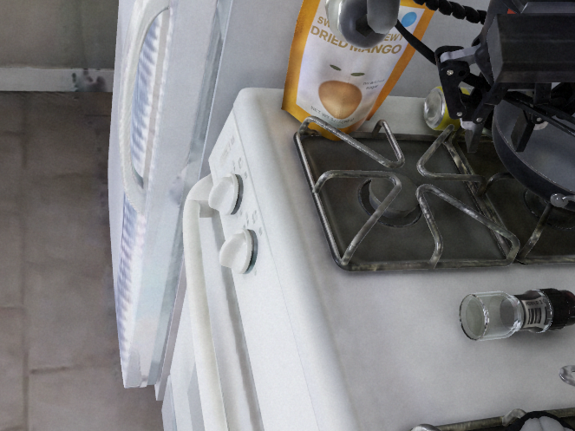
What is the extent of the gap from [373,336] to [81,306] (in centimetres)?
115.8

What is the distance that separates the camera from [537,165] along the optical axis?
2.662 feet

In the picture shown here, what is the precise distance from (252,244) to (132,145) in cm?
53.0

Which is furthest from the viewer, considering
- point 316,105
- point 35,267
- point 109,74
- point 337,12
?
point 109,74

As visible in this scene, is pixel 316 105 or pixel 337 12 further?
pixel 316 105

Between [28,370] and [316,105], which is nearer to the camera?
[316,105]

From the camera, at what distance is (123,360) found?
138.6 cm

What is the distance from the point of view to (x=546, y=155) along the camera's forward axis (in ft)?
2.73

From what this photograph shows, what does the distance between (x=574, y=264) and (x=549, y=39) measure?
1.440 feet

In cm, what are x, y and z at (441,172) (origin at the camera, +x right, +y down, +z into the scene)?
(19.8, -5.6, 84.5)

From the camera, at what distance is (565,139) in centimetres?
86.5

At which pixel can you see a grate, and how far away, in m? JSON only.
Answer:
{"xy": [326, 228], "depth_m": 0.697}

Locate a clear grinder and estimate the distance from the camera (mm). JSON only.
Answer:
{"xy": [477, 320], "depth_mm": 630}

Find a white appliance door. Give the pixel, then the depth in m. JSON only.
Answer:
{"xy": [161, 140], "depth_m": 0.910}

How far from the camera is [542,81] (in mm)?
408

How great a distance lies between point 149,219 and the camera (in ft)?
3.36

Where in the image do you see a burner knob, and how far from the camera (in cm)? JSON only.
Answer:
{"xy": [241, 259], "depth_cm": 72.5}

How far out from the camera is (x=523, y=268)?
2.430 feet

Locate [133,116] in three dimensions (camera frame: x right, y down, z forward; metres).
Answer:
(-0.271, -0.173, 1.154)

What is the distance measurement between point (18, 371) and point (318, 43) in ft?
3.64

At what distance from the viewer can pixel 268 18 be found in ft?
2.63
